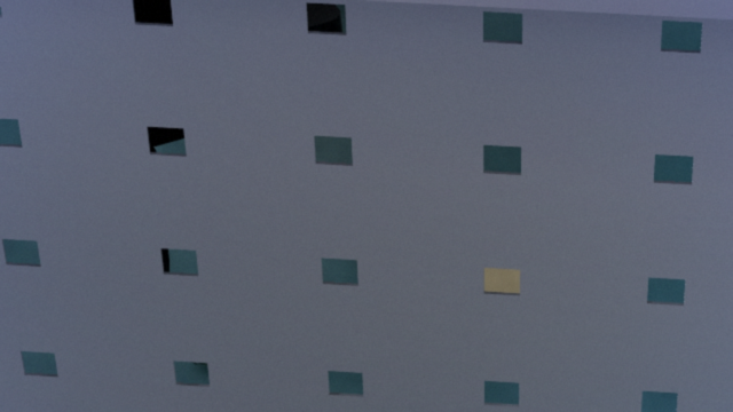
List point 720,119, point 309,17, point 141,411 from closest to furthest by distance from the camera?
point 720,119
point 141,411
point 309,17

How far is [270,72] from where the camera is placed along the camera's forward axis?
594 mm

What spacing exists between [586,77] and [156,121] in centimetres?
9.6

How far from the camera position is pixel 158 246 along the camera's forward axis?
0.63 m

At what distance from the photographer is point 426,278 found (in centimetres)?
63.1

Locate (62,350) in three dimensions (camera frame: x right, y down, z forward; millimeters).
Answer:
(-73, 35, 662)

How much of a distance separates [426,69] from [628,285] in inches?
2.98

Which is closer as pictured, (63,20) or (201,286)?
(63,20)

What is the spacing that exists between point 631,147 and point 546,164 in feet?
0.06

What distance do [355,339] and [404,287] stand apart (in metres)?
0.02

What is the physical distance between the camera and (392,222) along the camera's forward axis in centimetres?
62.0

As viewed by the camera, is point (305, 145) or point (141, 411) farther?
point (141, 411)

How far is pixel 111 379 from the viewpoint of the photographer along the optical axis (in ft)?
2.19

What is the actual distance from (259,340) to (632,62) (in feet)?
0.41

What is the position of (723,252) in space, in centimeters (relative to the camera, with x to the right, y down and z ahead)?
(7.9, 1.0, 61.4)

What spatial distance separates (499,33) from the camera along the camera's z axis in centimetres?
115.4

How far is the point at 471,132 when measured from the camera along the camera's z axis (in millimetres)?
599

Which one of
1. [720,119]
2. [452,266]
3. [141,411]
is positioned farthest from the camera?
[141,411]

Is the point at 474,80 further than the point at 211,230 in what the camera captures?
No

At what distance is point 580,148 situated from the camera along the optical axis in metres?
0.60

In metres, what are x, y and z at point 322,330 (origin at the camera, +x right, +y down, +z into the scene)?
(-0.010, 0.029, 0.646)

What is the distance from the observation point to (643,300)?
0.63m

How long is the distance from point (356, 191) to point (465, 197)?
0.02m
